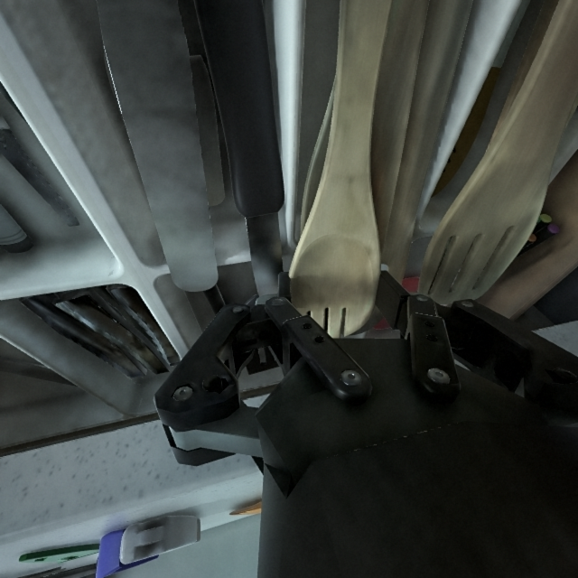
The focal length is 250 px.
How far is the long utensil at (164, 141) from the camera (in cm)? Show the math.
True span ≈ 2.9 cm
Endpoints: (132, 148), (199, 135)
Span in the image = √((199 - 132)² + (148 - 135)²) = 68 px
Distance from the camera = focal length · true span / span in the image = 250 · 2.9 / 68 = 10.7 cm
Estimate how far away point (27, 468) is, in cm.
12.8
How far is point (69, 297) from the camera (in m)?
0.170
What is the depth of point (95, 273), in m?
0.152
